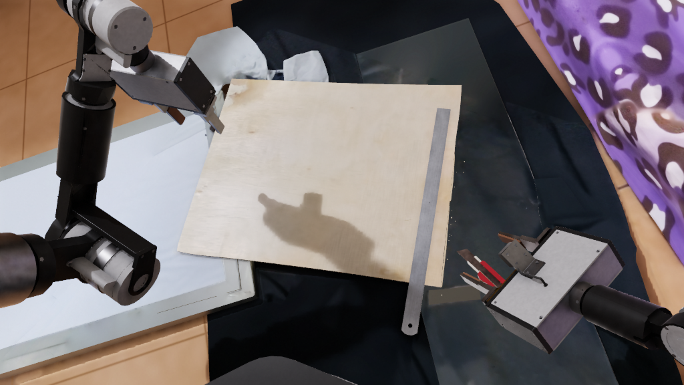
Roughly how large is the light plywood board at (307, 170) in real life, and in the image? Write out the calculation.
Actual span ≈ 50.5 cm
Edge pixels: (205, 159), (450, 186)
Span in pixels = √((450 − 205)² + (186 − 159)²) = 246 px
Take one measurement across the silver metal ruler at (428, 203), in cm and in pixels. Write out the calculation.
Actual span ≈ 43.8 cm
Edge pixels: (408, 334), (443, 108)
Span in pixels = √((443 − 408)² + (334 − 108)²) = 229 px
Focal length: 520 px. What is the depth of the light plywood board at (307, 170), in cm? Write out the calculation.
Depth = focal length × actual span ÷ span in pixels = 520 × 50.5 ÷ 246 = 106.7 cm
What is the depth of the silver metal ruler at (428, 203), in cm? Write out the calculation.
Depth = focal length × actual span ÷ span in pixels = 520 × 43.8 ÷ 229 = 99.5 cm
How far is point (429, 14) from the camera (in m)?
1.138
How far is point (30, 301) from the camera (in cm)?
104.0
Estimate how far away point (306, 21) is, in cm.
122.0
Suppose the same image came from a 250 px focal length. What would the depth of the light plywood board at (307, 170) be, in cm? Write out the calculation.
Depth = focal length × actual span ÷ span in pixels = 250 × 50.5 ÷ 246 = 51.3 cm
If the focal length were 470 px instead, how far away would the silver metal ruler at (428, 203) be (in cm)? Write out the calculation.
Depth = focal length × actual span ÷ span in pixels = 470 × 43.8 ÷ 229 = 89.9 cm
